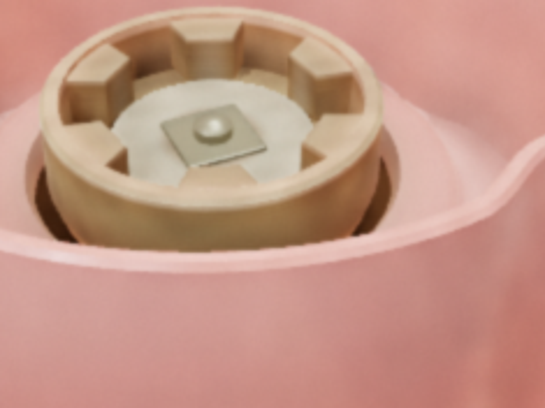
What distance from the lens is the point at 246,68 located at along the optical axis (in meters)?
0.142

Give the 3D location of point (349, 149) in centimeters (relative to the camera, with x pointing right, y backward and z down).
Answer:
(0.7, -11.9, -0.5)

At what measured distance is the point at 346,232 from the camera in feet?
0.408

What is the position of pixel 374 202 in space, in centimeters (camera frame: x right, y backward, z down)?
(1.1, -13.2, 0.0)

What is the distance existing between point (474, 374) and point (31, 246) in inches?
1.58

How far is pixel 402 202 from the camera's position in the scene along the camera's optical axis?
0.127 metres

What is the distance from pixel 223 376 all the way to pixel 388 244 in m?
0.016

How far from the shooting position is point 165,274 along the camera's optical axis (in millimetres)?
85

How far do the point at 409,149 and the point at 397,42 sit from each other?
0.095ft

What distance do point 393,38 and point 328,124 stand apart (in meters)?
0.041

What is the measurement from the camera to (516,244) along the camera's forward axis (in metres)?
0.099

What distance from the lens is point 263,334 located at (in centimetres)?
9.0

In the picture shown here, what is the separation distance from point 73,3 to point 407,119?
0.049 m

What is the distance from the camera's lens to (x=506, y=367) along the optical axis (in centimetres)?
11.3

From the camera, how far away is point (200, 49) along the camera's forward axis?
0.136 m

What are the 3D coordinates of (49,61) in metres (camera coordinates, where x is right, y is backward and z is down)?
(-0.030, -0.161, -0.019)

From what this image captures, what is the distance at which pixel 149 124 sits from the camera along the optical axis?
0.132 m
